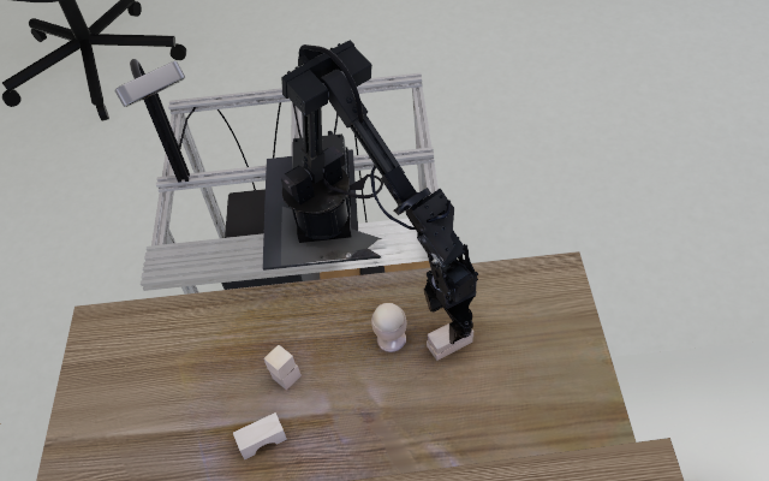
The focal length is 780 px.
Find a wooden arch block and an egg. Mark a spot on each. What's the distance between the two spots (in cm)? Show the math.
Wooden arch block: pixel (245, 441), depth ≈ 102.3 cm
Egg: pixel (389, 315), depth ≈ 107.4 cm
Difference in the image plane ≈ 25.0 cm
Depth difference = 107.4 - 102.3 = 5.1 cm
Distance = sqrt(difference in the image plane^2 + depth difference^2) = sqrt(25.0^2 + 5.1^2) = 25.5 cm
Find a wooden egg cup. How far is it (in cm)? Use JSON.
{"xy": [395, 336], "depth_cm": 108.8}
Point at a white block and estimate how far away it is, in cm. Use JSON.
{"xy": [278, 361], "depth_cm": 106.3}
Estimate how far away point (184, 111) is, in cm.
153.2
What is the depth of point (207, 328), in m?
1.179
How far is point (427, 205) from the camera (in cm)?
93.4
